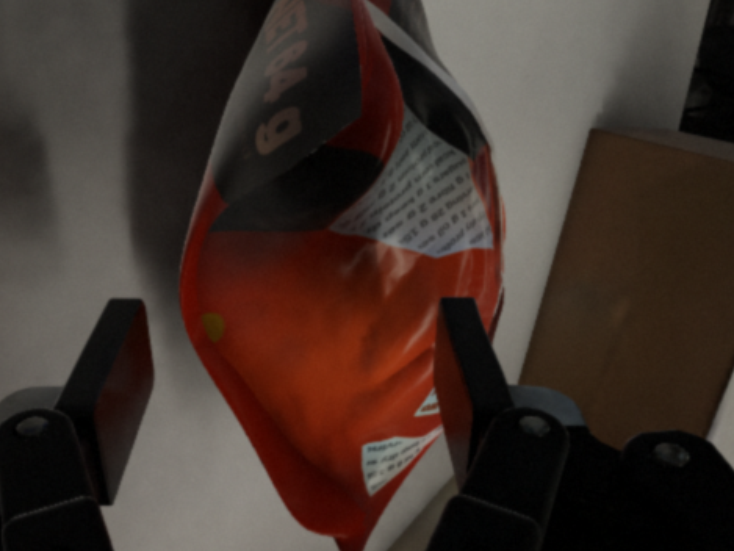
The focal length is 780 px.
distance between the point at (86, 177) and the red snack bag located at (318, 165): 72 millimetres.
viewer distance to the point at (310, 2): 177 millimetres.
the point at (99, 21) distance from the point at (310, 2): 48 millimetres.
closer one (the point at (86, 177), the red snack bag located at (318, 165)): The red snack bag located at (318, 165).
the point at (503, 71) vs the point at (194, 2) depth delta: 165 millimetres.
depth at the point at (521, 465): 112 millimetres.
